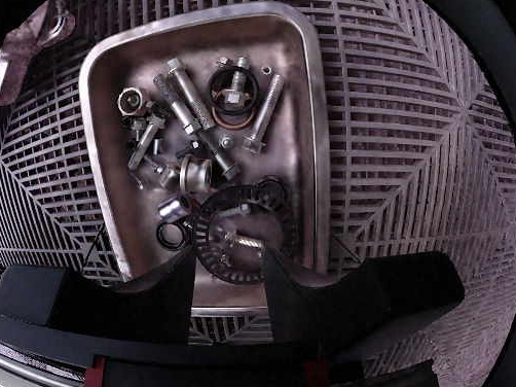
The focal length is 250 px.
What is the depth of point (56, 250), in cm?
26.9
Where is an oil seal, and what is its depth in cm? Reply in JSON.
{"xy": [274, 178], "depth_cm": 19.9}
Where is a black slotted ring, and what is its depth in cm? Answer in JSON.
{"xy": [194, 225], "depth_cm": 21.6}
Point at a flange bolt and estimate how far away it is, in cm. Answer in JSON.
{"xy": [230, 174], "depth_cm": 19.4}
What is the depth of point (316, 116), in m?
0.154
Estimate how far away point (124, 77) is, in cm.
18.3
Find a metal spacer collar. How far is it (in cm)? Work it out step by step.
Position in the image: (200, 174)
Edges: (195, 157), (195, 191)
Apparent span = 191 - 157 = 34 px
Real span ~ 2.6 cm
Distance from the camera = focal length * real span / apparent span = 250 * 2.6 / 34 = 19.1 cm
